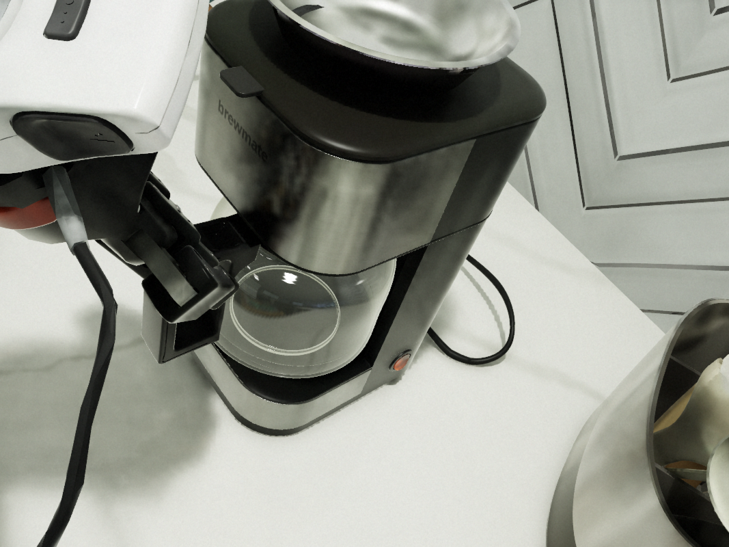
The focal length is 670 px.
Please report the distance between the lens and the surface at (287, 176). (in m) Roughly 0.315 m.
Please report the distance between the lens and the surface at (576, 100). (in m) Roughly 0.663 m.
Please report the distance between the lens and the surface at (574, 533). (in m) Roughly 0.432 m.
Please report the distance between the lens and the surface at (301, 416). (in m) Roughly 0.457 m.
